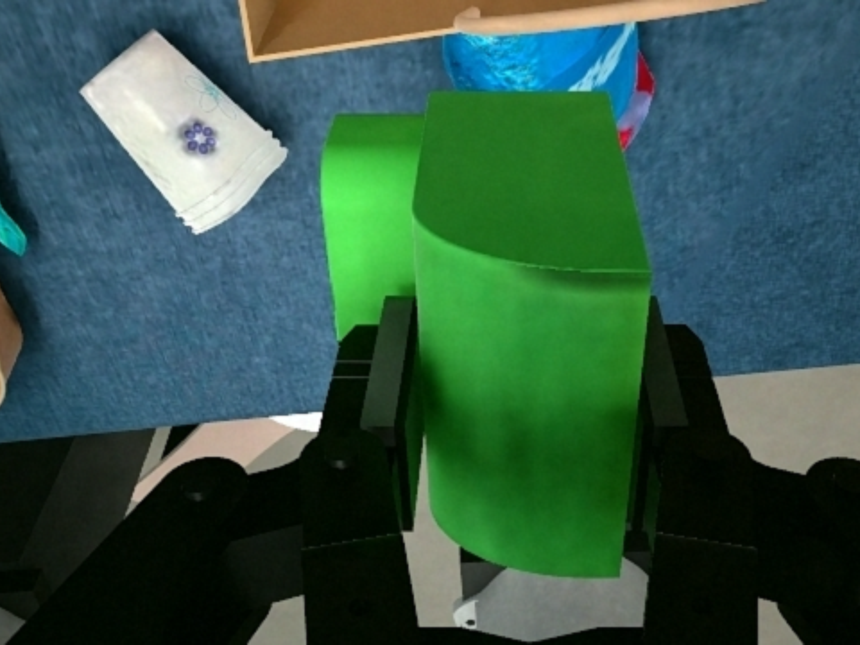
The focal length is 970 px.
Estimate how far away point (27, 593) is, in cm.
75.2
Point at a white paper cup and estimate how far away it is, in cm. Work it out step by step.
Location: (219, 146)
Opposite edges: (122, 52), (247, 201)
Apparent size = √((247 - 122)² + (201 - 52)²) = 194 px
Physical size ≈ 9.5 cm
Distance = focal length × physical size / apparent size = 970 × 9.5 / 194 = 47.5 cm
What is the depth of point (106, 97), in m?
0.50
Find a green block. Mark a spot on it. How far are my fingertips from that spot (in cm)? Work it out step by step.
Where the fingertips would meet: pixel (520, 357), depth ≈ 17.2 cm
Green block: pixel (518, 384), depth ≈ 14.6 cm
Forward = object depth - fingertip depth = 14.6 - 17.2 = -2.6 cm
Right of the fingertips ≈ -0.1 cm
Down from the fingertips ≈ 0.3 cm
Total distance = √(forward² + right² + down²) = √((-2.6)² + (-0.1)² + 0.3²) = 2.6 cm
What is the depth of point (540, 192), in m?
0.15
